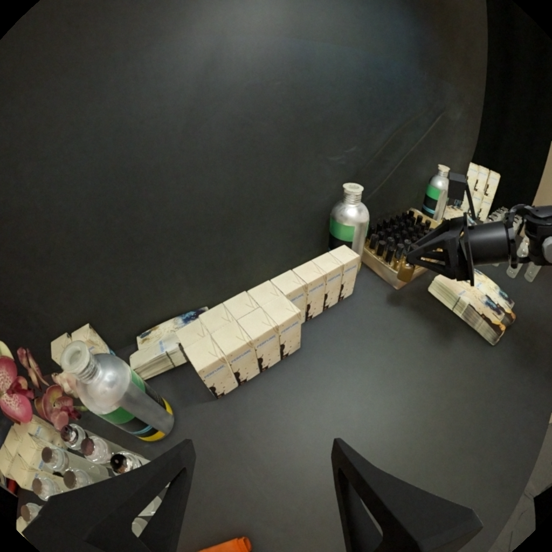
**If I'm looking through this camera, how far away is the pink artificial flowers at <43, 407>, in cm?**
20.2 centimeters

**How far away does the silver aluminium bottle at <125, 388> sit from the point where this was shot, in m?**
0.199 meters

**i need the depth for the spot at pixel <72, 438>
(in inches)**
6.5 inches

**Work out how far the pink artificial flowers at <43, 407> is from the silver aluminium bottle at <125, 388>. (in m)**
0.182 meters

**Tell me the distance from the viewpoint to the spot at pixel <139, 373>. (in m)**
0.325 meters

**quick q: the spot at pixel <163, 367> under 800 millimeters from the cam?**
Yep

